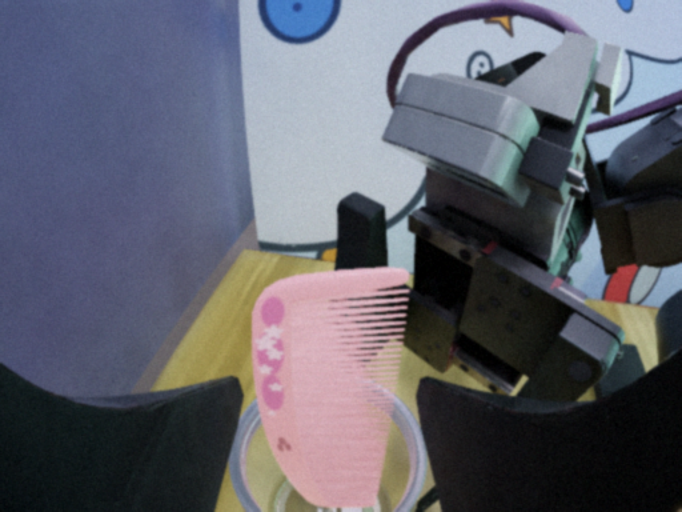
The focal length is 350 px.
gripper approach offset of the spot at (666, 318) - 5.0 centimetres
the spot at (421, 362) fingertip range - 21.1 centimetres
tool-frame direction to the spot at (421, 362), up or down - down
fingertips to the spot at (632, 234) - 14.2 centimetres to the right, 3.9 centimetres up, 3.4 centimetres forward
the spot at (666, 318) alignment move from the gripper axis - 24.3 centimetres to the right, 3.3 centimetres down
